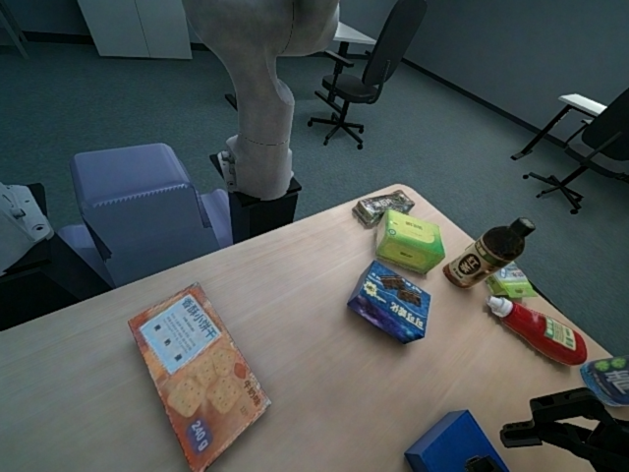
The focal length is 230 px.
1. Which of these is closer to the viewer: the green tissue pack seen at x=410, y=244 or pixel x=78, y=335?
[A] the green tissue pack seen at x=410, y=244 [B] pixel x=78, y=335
[B]
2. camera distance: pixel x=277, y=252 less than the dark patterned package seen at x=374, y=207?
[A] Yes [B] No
[A]
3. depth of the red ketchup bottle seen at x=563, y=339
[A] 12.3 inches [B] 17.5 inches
[B]
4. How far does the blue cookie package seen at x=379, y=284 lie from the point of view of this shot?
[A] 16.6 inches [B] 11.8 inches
[A]
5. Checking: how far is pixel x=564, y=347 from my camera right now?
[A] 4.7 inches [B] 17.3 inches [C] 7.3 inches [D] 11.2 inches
[B]
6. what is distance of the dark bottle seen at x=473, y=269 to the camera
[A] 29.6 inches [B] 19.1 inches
[B]
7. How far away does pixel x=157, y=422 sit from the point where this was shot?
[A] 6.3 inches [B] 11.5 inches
[B]
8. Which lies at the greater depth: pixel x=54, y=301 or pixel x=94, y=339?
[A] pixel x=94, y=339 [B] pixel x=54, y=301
[B]
